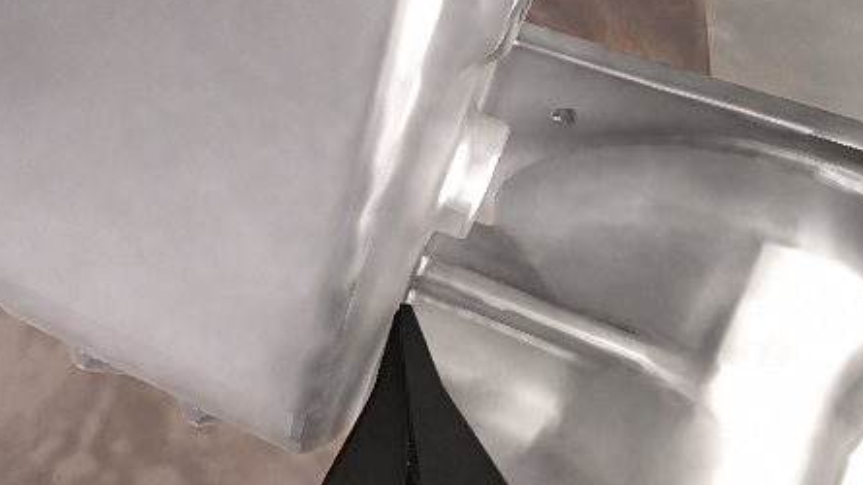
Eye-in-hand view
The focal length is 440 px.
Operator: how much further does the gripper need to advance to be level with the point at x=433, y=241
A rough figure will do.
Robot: 4cm.
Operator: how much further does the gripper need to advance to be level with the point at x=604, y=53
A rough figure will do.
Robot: 6cm.
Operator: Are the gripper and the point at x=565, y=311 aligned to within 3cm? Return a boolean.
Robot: False
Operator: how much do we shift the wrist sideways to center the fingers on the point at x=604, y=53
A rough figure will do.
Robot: Right: 6cm.
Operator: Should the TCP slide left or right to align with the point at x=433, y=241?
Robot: Right.
